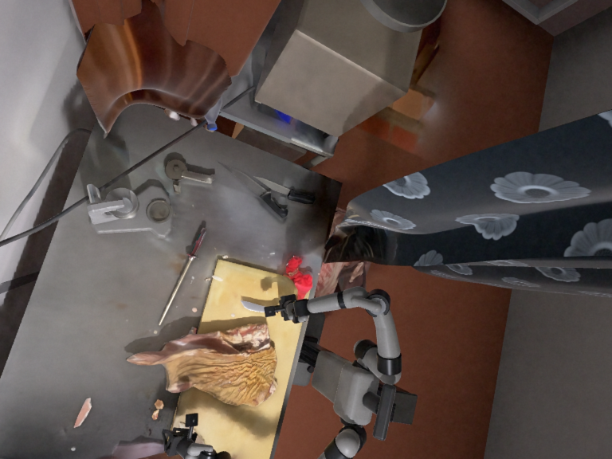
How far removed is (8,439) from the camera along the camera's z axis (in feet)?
4.326

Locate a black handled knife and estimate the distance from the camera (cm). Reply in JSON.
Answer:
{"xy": [253, 186], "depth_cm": 170.3}

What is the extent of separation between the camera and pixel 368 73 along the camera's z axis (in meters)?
1.110

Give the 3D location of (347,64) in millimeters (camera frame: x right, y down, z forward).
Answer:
(118, -474, 1098)

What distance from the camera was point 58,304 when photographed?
4.589 feet

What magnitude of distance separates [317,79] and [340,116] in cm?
21.9

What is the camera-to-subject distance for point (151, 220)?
1500mm

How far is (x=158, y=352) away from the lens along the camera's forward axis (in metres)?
1.455

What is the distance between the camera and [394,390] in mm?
1299

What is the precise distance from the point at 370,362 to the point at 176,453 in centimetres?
75.1

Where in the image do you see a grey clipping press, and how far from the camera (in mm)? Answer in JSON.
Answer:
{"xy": [122, 211], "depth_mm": 1185}

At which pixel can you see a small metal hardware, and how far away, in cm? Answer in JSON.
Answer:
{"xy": [174, 174], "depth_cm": 154.9}

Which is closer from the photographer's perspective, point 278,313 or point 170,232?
point 170,232

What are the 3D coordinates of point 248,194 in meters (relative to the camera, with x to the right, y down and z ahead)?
(-0.257, -0.154, 1.699)

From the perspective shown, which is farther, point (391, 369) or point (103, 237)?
point (103, 237)

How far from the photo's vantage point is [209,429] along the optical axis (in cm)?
155.5

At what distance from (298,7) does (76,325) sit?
4.364ft

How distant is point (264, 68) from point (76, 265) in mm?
1024

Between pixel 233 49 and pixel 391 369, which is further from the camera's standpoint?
pixel 391 369

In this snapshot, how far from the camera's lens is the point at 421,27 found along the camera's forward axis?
1023 millimetres
